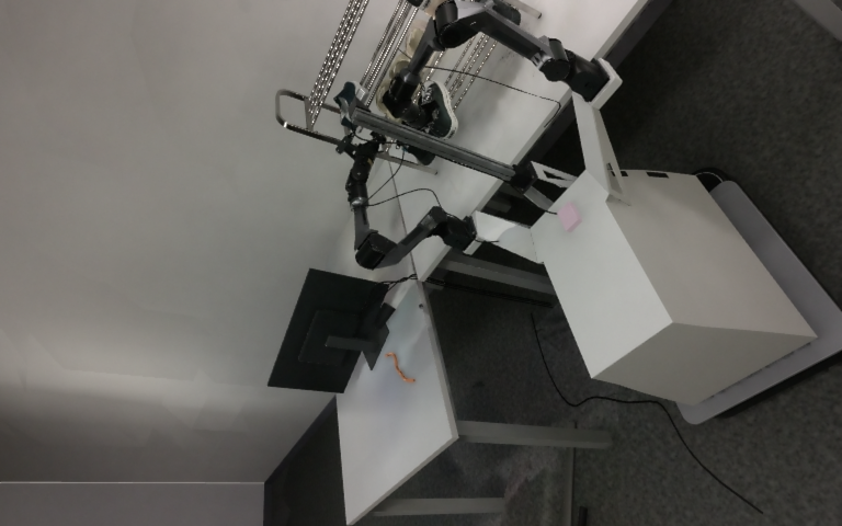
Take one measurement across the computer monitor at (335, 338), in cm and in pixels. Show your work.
Actual span ≈ 38.8 cm
Edge pixels: (289, 321), (379, 354)
Span in pixels = √((379 - 289)² + (354 - 321)²) = 96 px
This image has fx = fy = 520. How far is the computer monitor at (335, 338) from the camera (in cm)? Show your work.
Distance from the camera = focal length · actual span / span in pixels = 520 · 38.8 / 96 = 210.2 cm
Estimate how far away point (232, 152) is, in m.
2.32
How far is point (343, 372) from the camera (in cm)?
215.1
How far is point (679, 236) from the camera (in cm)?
138.0
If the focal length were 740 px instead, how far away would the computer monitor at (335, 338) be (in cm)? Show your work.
Distance from the camera = focal length · actual span / span in pixels = 740 · 38.8 / 96 = 299.1 cm
